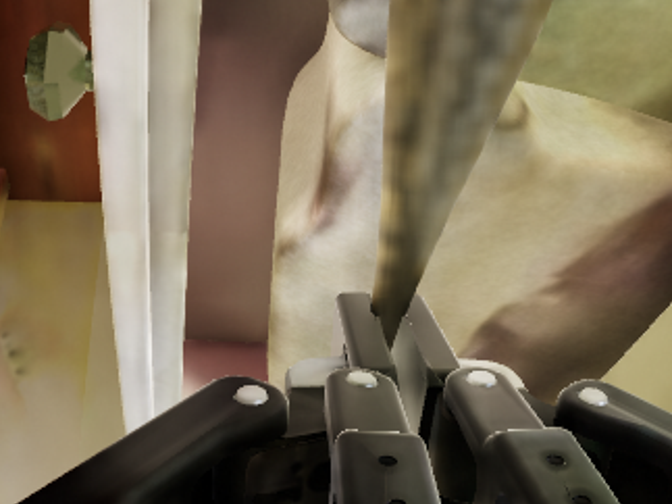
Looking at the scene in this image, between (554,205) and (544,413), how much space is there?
7.3 cm

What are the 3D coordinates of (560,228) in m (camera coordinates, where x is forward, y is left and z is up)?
(0.197, -0.057, 0.007)

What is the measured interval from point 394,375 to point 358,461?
4.0 centimetres

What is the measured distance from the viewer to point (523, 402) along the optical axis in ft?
0.40

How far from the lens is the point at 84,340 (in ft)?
4.03

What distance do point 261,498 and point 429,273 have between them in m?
0.11

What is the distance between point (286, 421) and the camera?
117mm

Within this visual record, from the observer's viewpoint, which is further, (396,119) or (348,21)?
(348,21)

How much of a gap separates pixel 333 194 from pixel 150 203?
0.148 feet

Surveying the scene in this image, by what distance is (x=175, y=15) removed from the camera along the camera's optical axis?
14.8cm

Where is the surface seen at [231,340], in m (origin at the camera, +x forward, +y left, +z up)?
(0.403, 0.053, -0.045)

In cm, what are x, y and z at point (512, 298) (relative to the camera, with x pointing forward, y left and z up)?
(22.8, -5.2, -1.3)

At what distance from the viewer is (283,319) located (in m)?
0.25

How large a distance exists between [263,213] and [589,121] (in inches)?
6.53

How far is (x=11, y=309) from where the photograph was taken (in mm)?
1236

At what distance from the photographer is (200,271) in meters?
0.35

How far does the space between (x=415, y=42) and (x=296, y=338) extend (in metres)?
0.16

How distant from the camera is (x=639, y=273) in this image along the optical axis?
218 millimetres

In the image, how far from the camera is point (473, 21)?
10.3 cm
